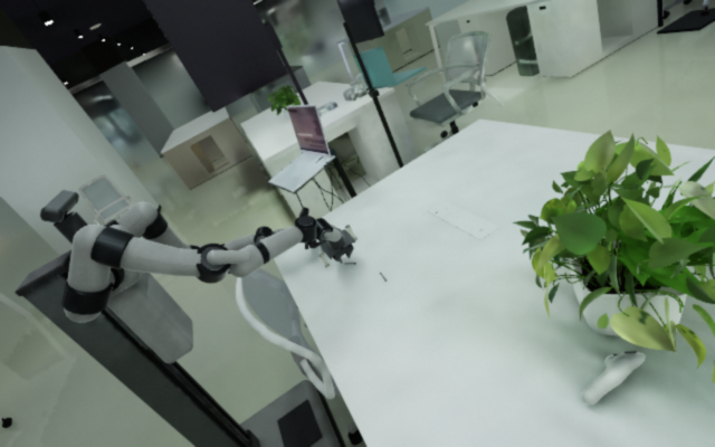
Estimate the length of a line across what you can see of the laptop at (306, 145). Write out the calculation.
True span ~ 38.1 cm
Edge pixels: (295, 193), (316, 107)
Apparent span = sqrt((316 - 295)**2 + (193 - 107)**2) = 89 px
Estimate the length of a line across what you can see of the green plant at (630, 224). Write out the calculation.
True span ~ 38.3 cm
Edge pixels: (595, 330), (660, 138)
Apparent span = sqrt((660 - 595)**2 + (330 - 138)**2) = 203 px
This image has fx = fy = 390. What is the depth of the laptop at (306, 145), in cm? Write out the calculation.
Distance from the camera = focal length * true span / apparent span = 390 * 38.1 / 89 = 167.0 cm
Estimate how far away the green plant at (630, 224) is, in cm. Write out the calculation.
Distance from the camera = focal length * true span / apparent span = 390 * 38.3 / 203 = 73.6 cm
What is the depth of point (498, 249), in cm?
109.6
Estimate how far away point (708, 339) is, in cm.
68.7
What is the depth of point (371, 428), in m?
0.81
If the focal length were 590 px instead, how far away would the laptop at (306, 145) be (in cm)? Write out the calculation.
Distance from the camera = focal length * true span / apparent span = 590 * 38.1 / 89 = 252.6 cm
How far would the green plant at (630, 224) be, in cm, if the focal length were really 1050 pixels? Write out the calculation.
Distance from the camera = focal length * true span / apparent span = 1050 * 38.3 / 203 = 198.1 cm
